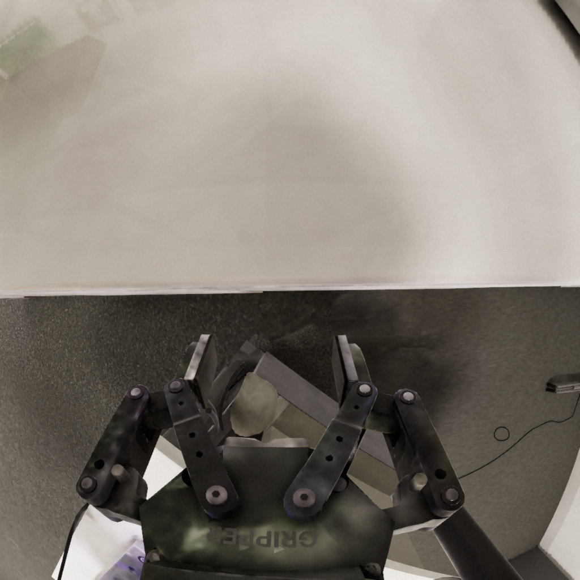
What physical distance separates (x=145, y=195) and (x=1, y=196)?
0.347 ft

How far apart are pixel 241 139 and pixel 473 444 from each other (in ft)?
4.58

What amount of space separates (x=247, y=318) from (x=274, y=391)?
0.48 metres

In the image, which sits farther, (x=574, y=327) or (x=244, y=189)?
(x=574, y=327)

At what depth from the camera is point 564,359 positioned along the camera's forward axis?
0.97 m

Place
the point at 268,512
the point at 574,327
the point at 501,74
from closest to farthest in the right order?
the point at 268,512
the point at 501,74
the point at 574,327

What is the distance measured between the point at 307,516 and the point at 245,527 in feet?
0.07

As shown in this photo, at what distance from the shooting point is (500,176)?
0.317 ft

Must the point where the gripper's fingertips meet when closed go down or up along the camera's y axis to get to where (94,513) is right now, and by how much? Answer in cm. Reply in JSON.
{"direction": "down", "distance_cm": 26.4}

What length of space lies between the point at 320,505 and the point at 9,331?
68.65 inches

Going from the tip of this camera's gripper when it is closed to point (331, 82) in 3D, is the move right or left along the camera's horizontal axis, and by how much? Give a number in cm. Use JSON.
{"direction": "right", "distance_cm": 2.6}

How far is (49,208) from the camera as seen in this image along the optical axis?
10.0 centimetres

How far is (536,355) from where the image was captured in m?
0.98

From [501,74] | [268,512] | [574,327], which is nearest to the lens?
[268,512]

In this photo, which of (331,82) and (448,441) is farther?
(448,441)

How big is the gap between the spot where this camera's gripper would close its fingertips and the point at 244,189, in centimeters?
9.6

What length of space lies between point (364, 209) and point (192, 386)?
106 mm

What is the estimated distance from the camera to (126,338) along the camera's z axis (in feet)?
3.29

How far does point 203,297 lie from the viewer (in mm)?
1001

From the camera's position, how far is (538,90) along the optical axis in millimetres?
97

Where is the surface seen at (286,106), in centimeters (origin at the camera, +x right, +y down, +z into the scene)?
(-0.1, -7.1, 9.8)

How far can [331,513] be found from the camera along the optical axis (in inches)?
2.89

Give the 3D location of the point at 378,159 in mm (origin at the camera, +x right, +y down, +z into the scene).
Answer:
(32, -48, 98)

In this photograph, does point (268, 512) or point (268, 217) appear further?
point (268, 217)

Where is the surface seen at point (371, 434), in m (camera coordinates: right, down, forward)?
(0.245, 0.432, 0.788)

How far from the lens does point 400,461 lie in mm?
101

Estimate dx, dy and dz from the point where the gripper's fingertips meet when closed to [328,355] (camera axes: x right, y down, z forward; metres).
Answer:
(0.141, 0.198, 0.824)
